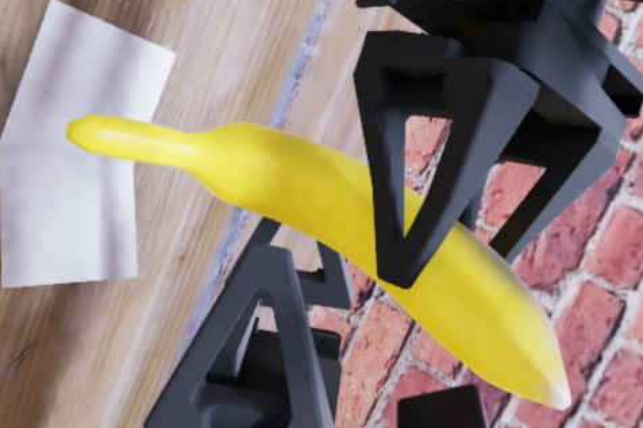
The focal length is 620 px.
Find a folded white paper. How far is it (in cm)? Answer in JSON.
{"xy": [79, 236], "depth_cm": 36.5}
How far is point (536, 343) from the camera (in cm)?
17.6
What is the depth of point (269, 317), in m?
0.729
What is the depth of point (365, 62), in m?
0.219
